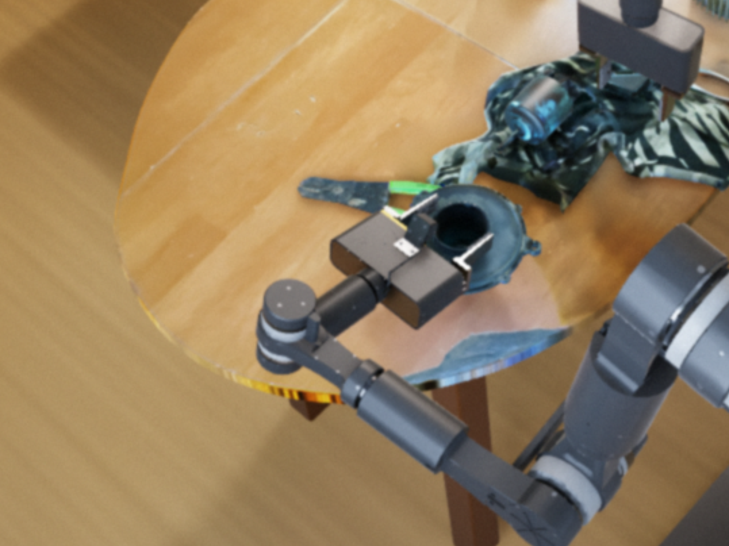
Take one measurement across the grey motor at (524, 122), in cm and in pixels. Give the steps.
Actual size ~ 13.8 cm
Opposite edges: (497, 150), (570, 78)
Size in pixels = sqrt((570 - 497)**2 + (150 - 78)**2) = 103 px
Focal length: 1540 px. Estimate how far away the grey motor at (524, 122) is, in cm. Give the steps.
Distance from the camera = focal length * actual size / size in pixels = 1540 * 13.8 / 103 = 206.3 cm
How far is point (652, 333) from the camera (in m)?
1.233
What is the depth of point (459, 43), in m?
2.162
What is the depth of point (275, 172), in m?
2.044
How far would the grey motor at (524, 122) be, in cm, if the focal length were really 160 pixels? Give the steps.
Distance from the camera = focal length * actual size / size in pixels = 160 * 13.8 / 103 = 21.4 cm
